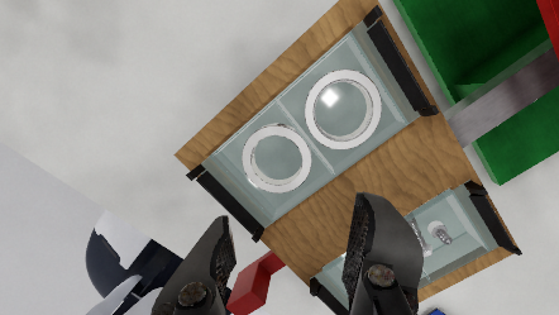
the white ring located at <285, 132> camera range (metres): 0.16
the white ring located at <285, 132> physical width (metres): 0.05
sensor-to-transparent blister tray located at <468, 238> distance (metres): 0.21
